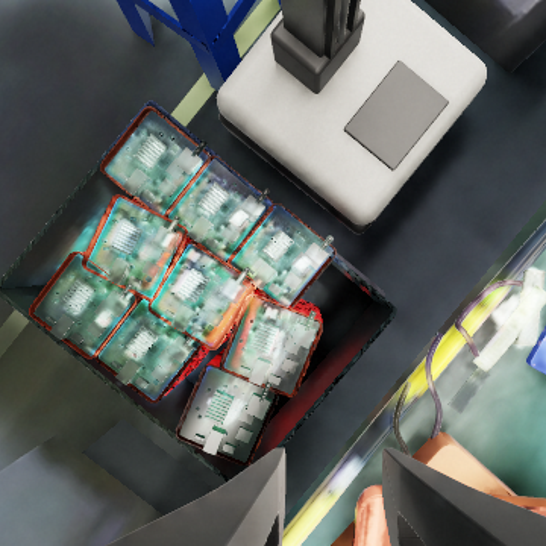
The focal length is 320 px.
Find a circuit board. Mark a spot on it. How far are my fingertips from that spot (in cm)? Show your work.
Where the fingertips would meet: at (333, 472), depth ≈ 8.2 cm
Circuit board: at (149, 240), depth ≈ 49.7 cm
Forward = object depth − fingertip depth = 49.7 − 8.2 = 41.5 cm
Right of the fingertips ≈ -26.1 cm
Down from the fingertips ≈ -10.2 cm
Total distance = √(forward² + right² + down²) = √(41.5² + (-26.1)² + (-10.2)²) = 50.1 cm
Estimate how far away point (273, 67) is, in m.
0.72
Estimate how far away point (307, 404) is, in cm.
54.4
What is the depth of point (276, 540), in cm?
6.6
